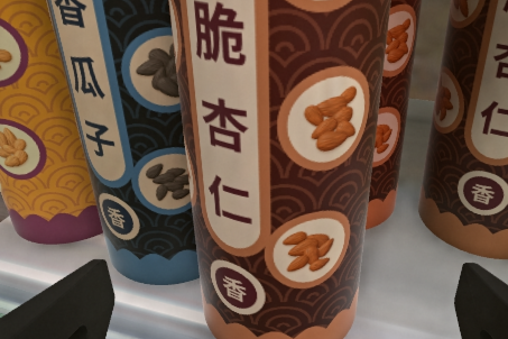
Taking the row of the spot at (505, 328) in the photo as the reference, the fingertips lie above it.
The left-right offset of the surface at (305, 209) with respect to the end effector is 0.6 cm to the right.
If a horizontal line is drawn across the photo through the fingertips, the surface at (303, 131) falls above it.
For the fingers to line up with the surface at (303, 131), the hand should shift 0.5 cm to the right.
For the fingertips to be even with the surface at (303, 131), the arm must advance 3.1 cm.
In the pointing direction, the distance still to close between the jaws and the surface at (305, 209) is 3.1 cm.
